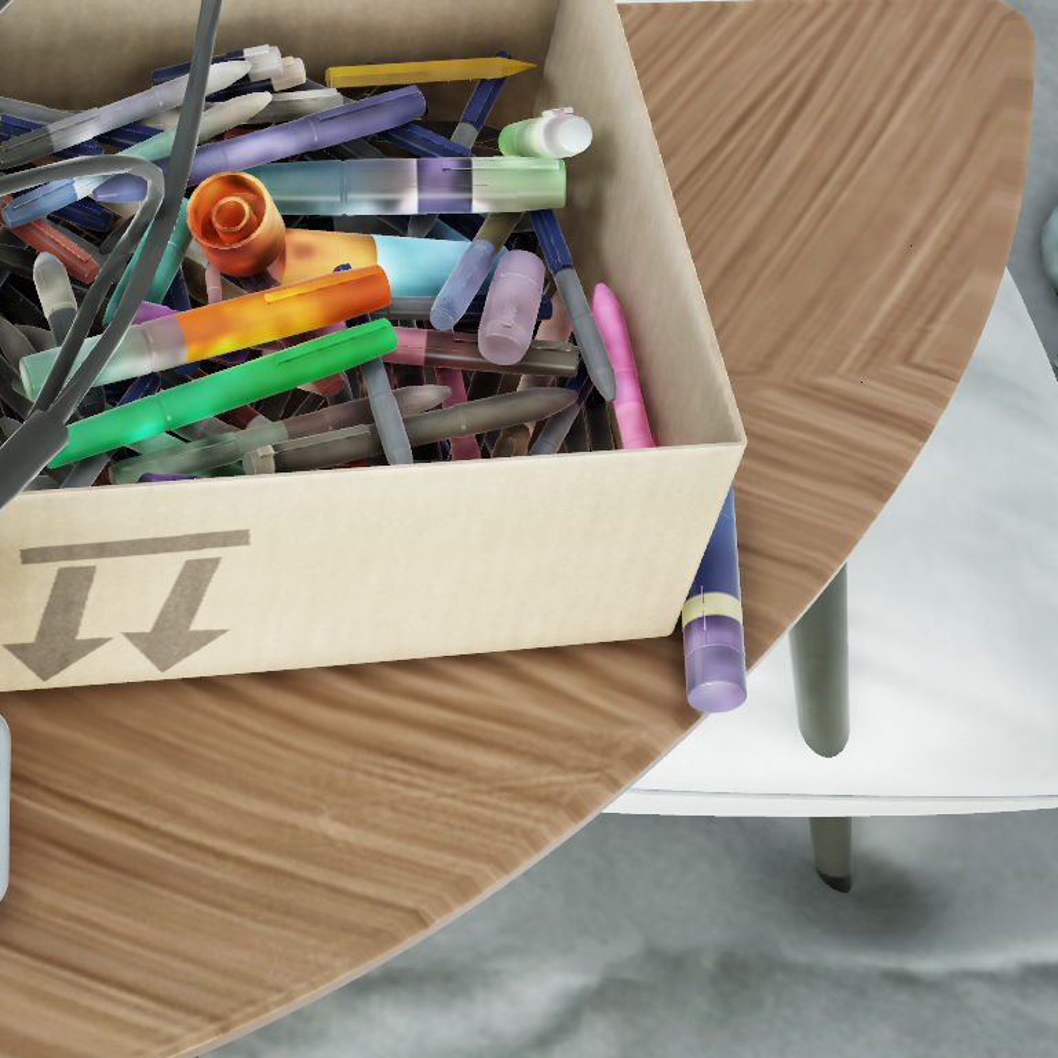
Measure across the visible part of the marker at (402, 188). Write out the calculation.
True span ≈ 1.7 cm
Edge pixels: (402, 158), (403, 213)
Span in pixels = sqrt((403 - 402)^2 + (213 - 158)^2) = 55 px
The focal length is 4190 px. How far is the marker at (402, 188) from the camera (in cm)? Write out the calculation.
Distance from the camera = focal length * true span / span in pixels = 4190 * 1.7 / 55 = 129.5 cm
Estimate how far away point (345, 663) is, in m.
1.25
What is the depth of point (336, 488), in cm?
116.8
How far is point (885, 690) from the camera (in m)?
1.72
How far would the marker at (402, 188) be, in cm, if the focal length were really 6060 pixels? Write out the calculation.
Distance from the camera = focal length * true span / span in pixels = 6060 * 1.7 / 55 = 187.3 cm
